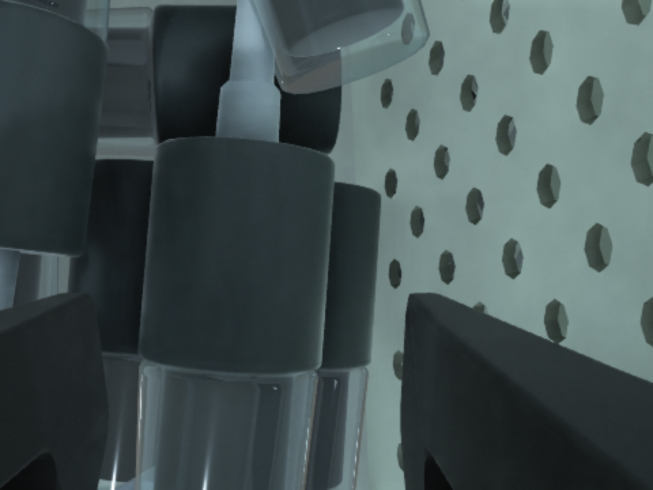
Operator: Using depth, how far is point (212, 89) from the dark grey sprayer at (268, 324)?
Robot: ~3.4 cm
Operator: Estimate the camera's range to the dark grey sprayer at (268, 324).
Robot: ~8.0 cm
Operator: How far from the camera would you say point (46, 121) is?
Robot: ~7.8 cm
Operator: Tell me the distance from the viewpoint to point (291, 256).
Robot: ~8.2 cm
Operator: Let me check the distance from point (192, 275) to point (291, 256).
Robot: ~1.0 cm
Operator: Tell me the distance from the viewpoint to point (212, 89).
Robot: ~9.9 cm
